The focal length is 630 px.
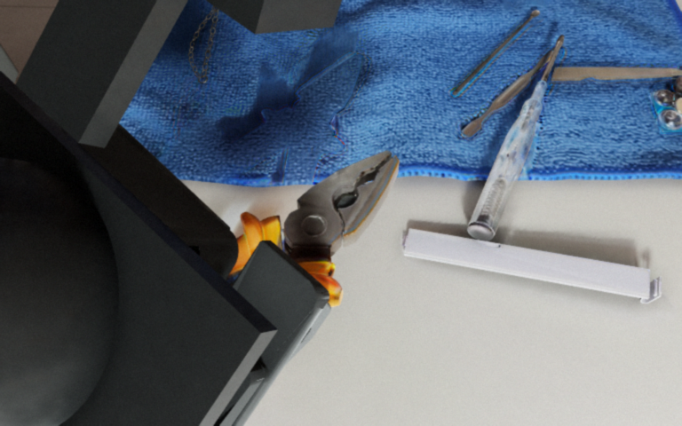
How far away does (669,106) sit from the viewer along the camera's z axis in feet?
1.07

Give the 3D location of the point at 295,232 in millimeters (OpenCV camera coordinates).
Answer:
(-17, 7, 228)

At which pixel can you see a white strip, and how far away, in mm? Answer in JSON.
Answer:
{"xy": [604, 280], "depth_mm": 271}

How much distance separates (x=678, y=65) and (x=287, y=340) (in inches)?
12.01

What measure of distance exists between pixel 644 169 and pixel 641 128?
0.03 meters

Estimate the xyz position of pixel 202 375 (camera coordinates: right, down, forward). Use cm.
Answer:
(-2.4, 2.9, 11.1)

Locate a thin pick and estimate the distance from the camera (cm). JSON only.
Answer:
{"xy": [505, 42], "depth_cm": 35.2}

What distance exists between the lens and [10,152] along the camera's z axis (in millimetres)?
136

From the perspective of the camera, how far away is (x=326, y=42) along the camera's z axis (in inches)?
14.08

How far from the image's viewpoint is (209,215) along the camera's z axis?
0.478 ft

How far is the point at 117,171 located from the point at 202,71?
218mm

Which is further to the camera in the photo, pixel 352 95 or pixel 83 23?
pixel 352 95

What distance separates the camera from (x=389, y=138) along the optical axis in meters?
0.32

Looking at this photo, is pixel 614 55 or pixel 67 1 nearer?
pixel 67 1

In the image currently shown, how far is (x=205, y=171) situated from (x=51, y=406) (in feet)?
0.68

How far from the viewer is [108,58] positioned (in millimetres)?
106

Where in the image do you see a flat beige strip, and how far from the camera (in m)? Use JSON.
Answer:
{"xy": [590, 72], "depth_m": 0.339}

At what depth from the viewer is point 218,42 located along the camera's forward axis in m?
0.36

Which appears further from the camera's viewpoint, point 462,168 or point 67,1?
point 462,168

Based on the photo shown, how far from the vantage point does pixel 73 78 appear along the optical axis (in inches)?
4.28

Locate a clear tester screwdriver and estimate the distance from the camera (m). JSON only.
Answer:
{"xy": [503, 178], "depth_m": 0.291}
